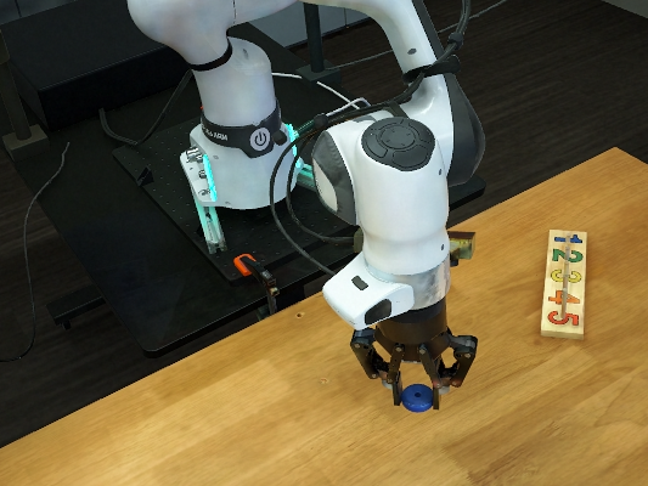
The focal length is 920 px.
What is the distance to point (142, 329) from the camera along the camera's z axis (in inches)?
51.24

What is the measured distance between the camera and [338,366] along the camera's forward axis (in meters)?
1.21

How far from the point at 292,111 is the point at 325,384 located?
27.54 inches

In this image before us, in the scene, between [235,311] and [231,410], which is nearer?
[231,410]

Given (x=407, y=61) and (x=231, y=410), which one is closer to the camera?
(x=407, y=61)

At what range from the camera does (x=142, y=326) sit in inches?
51.47

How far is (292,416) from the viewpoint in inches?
45.45

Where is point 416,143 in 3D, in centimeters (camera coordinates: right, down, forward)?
(8.4, -9.0, 84.3)

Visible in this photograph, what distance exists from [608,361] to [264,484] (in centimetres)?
46.2

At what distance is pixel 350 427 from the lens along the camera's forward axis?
3.714 ft

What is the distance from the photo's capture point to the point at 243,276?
1355 millimetres

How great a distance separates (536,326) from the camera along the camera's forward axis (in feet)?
4.06

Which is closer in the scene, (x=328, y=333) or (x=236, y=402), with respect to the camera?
(x=236, y=402)

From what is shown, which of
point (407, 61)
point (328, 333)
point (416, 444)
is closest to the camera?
point (407, 61)

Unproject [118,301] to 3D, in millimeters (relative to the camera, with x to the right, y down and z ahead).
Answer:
(-301, 86, 1354)

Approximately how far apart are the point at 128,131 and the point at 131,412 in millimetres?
707

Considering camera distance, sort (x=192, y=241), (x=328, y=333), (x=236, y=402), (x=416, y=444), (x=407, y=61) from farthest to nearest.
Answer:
(x=192, y=241) > (x=328, y=333) > (x=236, y=402) > (x=416, y=444) > (x=407, y=61)

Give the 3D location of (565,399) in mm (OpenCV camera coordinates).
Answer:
(297, 192, 1134)

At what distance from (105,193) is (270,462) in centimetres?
66.7

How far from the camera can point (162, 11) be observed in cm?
121.0

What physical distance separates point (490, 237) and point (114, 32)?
92.2 centimetres

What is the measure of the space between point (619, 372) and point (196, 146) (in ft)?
2.39

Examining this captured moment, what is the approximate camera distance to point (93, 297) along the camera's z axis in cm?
239.8
